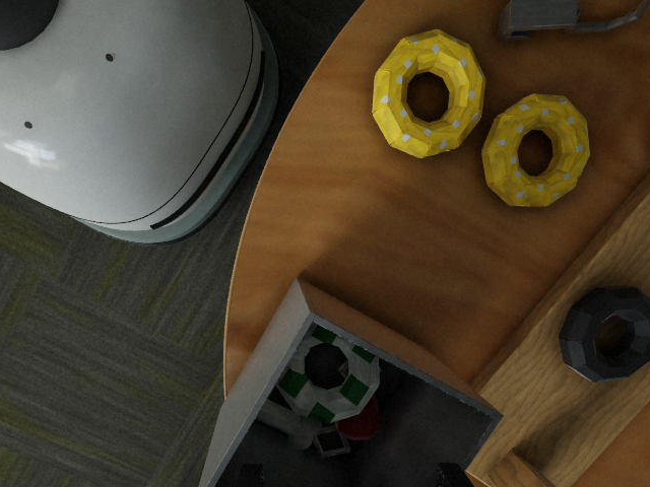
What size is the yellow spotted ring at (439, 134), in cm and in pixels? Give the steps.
Actual size ≈ 5.3 cm
Edges: (385, 60), (473, 128)
Size in pixels = √((473 − 385)² + (128 − 60)²) = 111 px
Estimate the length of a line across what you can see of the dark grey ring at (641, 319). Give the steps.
Actual size ≈ 5.5 cm
Edges: (587, 379), (633, 287)
Size in pixels = √((633 − 587)² + (379 − 287)²) = 103 px
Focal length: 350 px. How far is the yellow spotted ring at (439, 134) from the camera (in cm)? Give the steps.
Depth = focal length × actual size / size in pixels = 350 × 5.3 / 111 = 16.7 cm
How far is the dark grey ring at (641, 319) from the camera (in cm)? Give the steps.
Depth = focal length × actual size / size in pixels = 350 × 5.5 / 103 = 18.7 cm
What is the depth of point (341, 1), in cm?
85.0
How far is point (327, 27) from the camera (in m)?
0.858
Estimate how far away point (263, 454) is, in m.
0.181
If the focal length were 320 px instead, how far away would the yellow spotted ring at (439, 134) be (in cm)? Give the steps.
Depth = focal length × actual size / size in pixels = 320 × 5.3 / 111 = 15.3 cm
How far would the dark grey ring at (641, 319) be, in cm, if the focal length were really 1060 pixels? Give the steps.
Depth = focal length × actual size / size in pixels = 1060 × 5.5 / 103 = 56.6 cm
